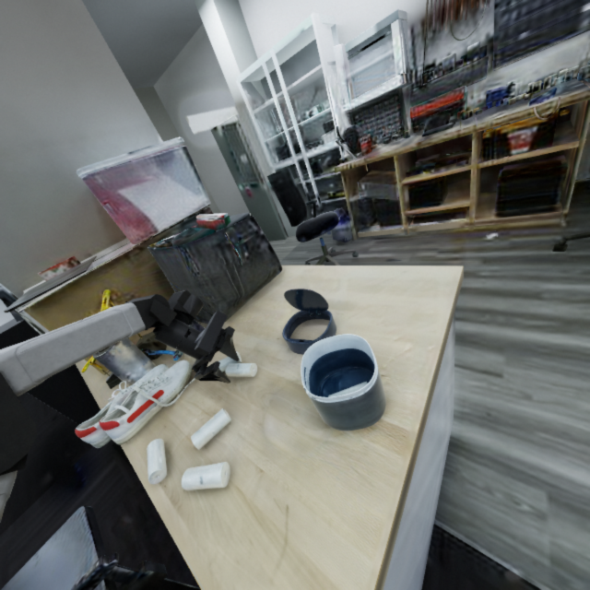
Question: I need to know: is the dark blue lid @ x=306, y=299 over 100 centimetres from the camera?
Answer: no

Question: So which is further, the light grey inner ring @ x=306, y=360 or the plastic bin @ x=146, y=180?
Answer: the plastic bin

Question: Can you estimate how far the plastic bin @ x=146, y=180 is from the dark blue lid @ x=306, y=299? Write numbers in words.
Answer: eighty-eight centimetres

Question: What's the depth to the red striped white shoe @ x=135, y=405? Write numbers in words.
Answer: sixty centimetres

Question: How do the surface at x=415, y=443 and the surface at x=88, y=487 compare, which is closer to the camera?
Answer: the surface at x=415, y=443

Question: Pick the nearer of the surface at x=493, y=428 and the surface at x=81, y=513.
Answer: the surface at x=81, y=513

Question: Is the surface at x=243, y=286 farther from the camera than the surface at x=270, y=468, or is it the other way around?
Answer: the surface at x=243, y=286

